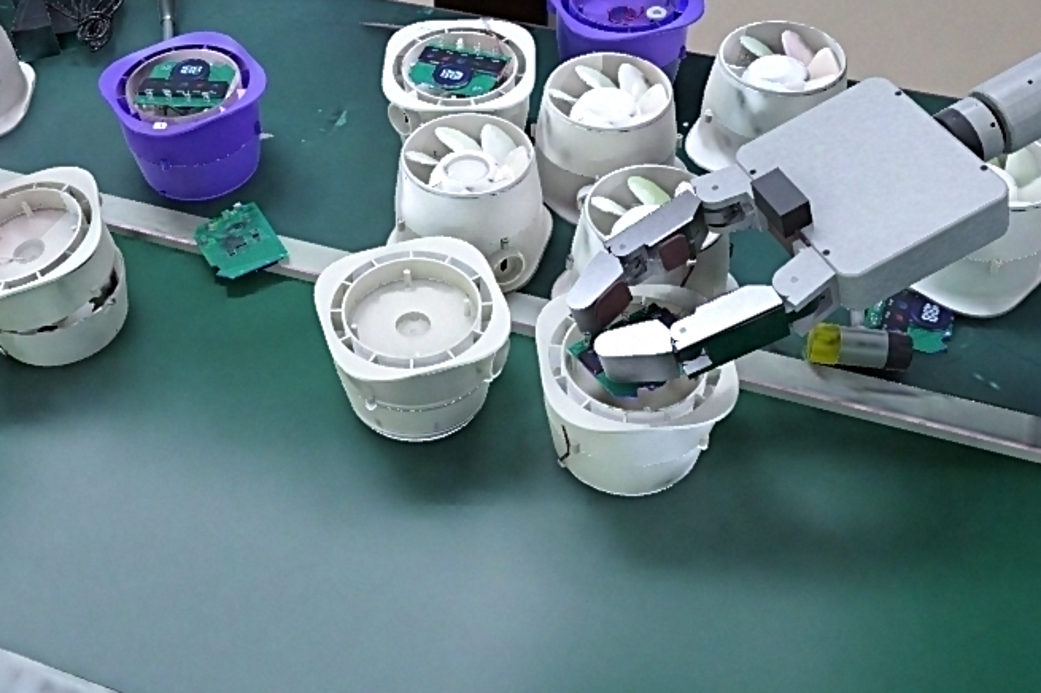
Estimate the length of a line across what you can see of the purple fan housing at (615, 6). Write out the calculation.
Actual size ≈ 15.9 cm
Edges: (546, 0), (702, 15)
Size in pixels = √((702 − 546)² + (15 − 0)²) = 157 px
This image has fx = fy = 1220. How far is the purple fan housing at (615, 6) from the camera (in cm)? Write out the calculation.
Depth = focal length × actual size ÷ size in pixels = 1220 × 15.9 ÷ 157 = 123.6 cm
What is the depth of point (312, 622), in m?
0.86
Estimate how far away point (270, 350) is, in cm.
104.5
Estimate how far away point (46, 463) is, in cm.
97.3
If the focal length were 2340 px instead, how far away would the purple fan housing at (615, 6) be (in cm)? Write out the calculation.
Depth = focal length × actual size ÷ size in pixels = 2340 × 15.9 ÷ 157 = 237.0 cm
